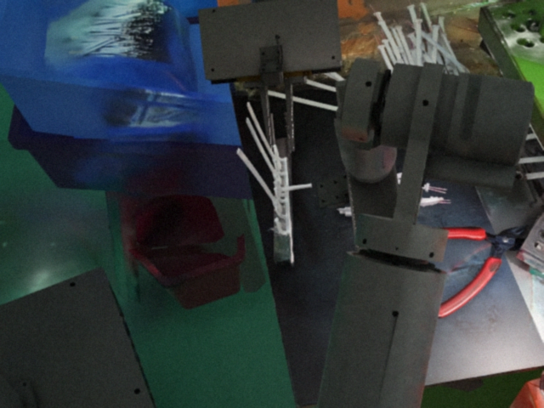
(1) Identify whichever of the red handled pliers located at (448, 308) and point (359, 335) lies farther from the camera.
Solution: The red handled pliers located at (448, 308) is the farther one.
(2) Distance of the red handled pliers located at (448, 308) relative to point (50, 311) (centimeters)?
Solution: Around 75.0 centimetres.
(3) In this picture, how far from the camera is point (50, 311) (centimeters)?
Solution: I'd estimate 117.1 centimetres.
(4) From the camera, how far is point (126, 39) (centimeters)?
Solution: It's about 124.0 centimetres away.
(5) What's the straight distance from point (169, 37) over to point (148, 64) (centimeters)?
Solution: My estimate is 13.8 centimetres.
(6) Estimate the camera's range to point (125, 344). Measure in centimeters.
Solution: About 113.0 centimetres from the camera.
